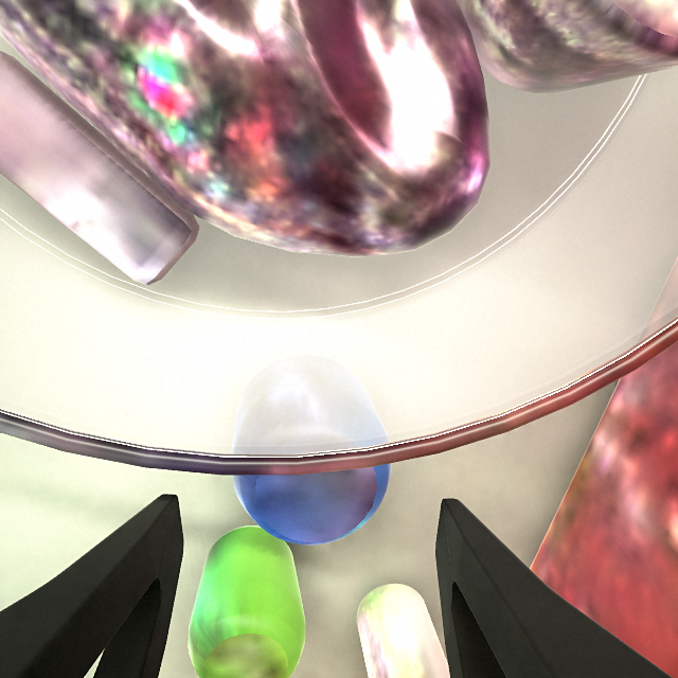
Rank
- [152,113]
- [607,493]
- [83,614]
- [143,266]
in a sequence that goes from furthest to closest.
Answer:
[607,493] > [143,266] > [152,113] > [83,614]

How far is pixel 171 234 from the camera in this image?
11.1 cm

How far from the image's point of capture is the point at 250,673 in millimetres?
118

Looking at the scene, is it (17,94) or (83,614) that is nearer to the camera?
(83,614)

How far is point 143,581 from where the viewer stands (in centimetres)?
8.8

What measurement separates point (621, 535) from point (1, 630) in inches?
4.83

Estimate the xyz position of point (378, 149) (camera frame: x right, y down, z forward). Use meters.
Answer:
(0.007, -0.032, 0.096)

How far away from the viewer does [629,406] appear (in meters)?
0.142

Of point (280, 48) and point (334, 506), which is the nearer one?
point (280, 48)

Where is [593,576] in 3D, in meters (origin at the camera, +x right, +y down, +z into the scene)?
(0.060, 0.056, 0.135)

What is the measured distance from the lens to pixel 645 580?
11.9 cm

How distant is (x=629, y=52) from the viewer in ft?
0.276

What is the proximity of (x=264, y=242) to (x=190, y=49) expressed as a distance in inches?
1.42

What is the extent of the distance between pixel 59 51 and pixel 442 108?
0.062 m

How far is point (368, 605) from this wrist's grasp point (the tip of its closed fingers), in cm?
6.2

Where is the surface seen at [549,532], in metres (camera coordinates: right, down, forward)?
(0.059, 0.054, 0.160)

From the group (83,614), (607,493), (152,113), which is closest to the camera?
(83,614)

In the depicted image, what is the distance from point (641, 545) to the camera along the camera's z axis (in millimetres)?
123

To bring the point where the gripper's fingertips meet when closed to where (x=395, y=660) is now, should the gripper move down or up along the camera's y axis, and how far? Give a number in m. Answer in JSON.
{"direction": "down", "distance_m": 0.042}

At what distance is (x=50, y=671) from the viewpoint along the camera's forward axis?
0.062m

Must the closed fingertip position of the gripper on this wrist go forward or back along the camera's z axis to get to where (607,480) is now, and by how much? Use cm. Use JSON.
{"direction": "forward", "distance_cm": 3.1}

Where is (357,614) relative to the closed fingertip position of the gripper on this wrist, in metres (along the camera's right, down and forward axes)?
(0.011, 0.042, 0.050)

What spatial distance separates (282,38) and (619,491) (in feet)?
0.399

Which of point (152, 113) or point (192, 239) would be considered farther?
point (192, 239)

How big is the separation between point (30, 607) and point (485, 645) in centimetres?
6.8

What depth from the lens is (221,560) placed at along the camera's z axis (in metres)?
0.135
